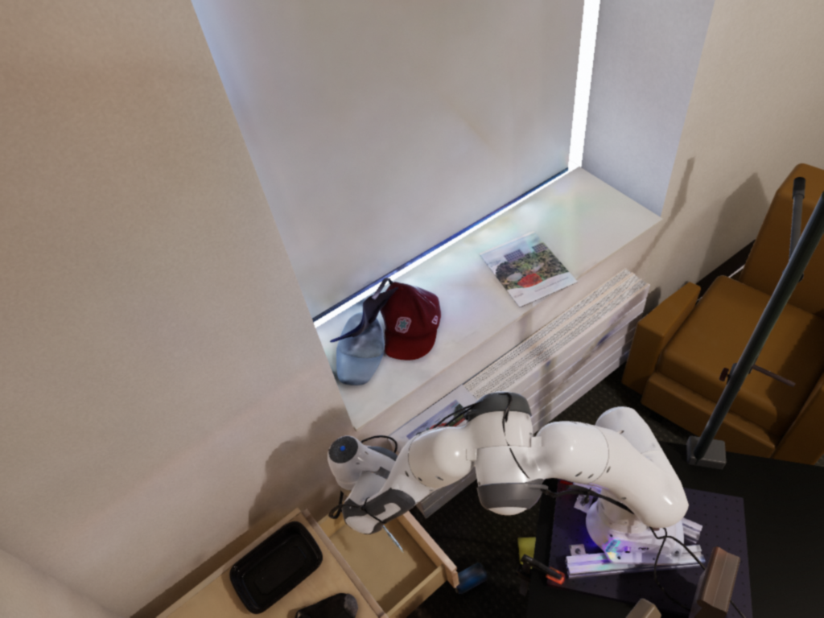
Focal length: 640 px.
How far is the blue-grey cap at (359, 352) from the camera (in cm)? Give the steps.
Physical size ≈ 14.9 cm
Edge pixels: (336, 352), (383, 352)
Apparent size = 383 - 336 = 47 px
Depth = focal length × physical size / apparent size = 640 × 14.9 / 47 = 202.9 cm
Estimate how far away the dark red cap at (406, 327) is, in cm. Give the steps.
Physical size ≈ 24.6 cm
Edge pixels: (399, 359), (417, 286)
Apparent size = √((417 - 399)² + (359 - 286)²) = 75 px
Depth = focal length × physical size / apparent size = 640 × 24.6 / 75 = 209.9 cm
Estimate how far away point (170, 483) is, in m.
1.508
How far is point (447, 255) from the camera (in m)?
2.240
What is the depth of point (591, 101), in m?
2.224
